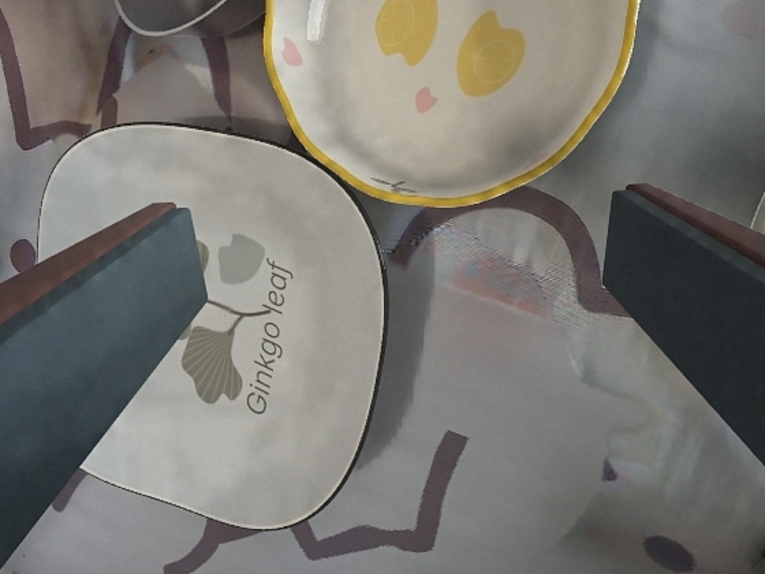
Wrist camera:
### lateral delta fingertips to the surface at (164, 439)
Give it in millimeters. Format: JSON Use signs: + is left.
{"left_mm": 128}

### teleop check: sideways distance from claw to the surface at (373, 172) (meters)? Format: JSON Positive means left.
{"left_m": 0.012}

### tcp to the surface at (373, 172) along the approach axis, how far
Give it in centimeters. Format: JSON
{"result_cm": 12.3}

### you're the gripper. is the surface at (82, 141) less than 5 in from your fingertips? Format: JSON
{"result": false}

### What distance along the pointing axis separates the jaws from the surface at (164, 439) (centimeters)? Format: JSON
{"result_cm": 11.6}

